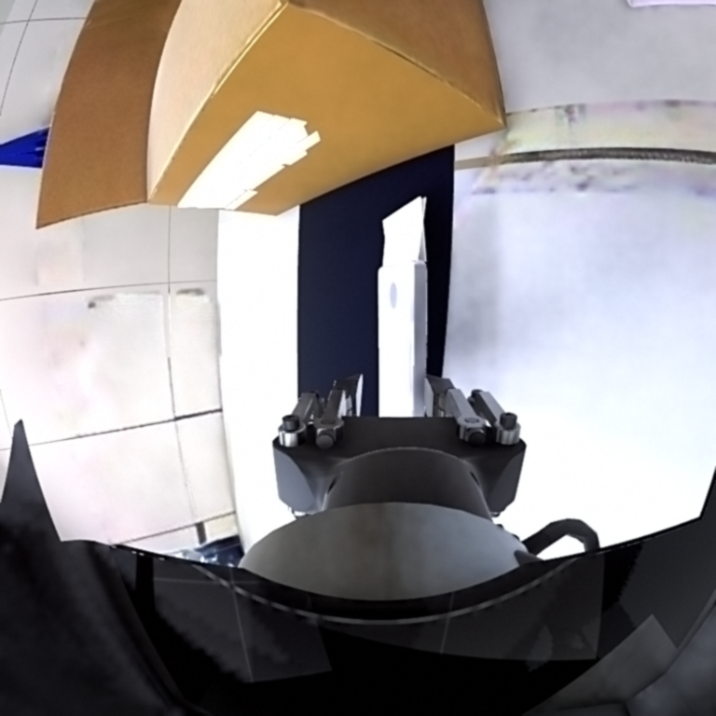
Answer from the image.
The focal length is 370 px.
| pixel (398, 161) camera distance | 248 millimetres. |
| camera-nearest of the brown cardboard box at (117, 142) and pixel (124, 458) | The brown cardboard box at (117, 142). |
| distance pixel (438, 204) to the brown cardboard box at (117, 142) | 350 millimetres. |
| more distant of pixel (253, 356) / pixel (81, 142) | Pixel (253, 356). |
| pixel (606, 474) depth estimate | 160 millimetres. |
